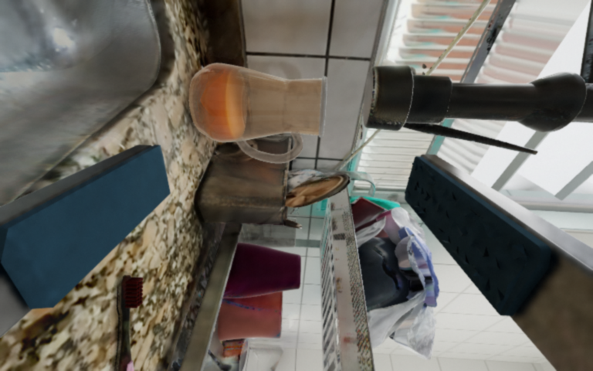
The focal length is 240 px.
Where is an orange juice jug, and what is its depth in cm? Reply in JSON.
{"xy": [258, 99], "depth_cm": 30.3}
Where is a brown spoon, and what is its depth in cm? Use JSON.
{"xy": [316, 192], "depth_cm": 33.2}
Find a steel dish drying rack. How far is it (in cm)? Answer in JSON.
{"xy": [343, 233], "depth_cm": 41.7}
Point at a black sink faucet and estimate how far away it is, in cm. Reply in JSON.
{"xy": [441, 97], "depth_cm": 18.0}
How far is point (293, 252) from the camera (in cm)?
78.9
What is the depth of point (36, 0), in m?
0.240
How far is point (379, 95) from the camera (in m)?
0.179
